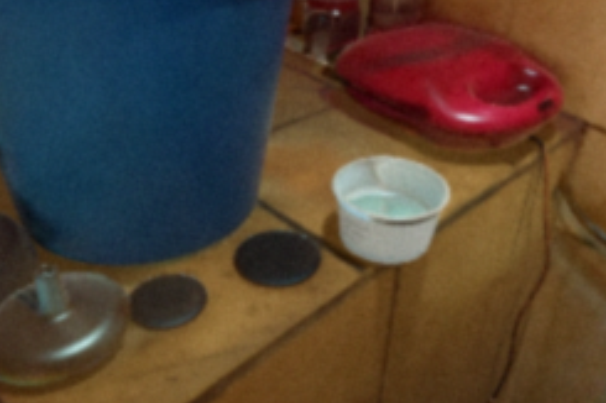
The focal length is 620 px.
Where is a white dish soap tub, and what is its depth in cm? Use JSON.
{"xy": [382, 221], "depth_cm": 51.5}
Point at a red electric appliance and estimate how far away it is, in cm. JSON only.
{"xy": [476, 112], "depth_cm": 68.1}
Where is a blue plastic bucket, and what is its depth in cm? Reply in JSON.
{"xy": [149, 72], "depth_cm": 41.6}
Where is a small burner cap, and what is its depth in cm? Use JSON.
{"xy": [164, 312], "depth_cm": 46.7}
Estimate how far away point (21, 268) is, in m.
0.486
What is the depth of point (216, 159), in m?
0.492
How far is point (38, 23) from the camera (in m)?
0.384
